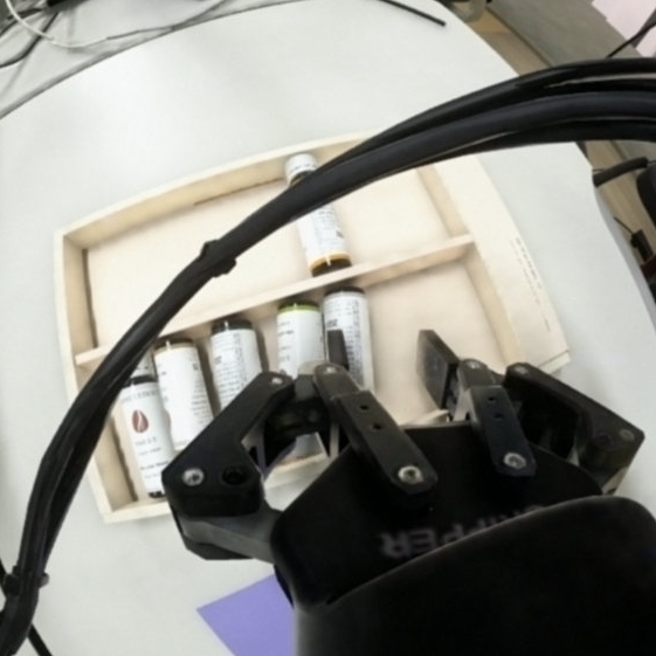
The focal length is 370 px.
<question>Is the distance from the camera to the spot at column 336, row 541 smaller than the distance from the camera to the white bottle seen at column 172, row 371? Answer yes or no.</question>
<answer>yes</answer>
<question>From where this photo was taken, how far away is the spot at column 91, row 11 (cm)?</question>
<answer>28.0</answer>
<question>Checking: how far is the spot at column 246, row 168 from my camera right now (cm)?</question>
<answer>20.3</answer>
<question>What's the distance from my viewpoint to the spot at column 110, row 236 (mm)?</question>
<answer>208</answer>
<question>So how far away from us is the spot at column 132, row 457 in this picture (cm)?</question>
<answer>18.1</answer>
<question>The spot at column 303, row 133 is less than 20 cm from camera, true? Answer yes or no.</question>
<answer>no</answer>
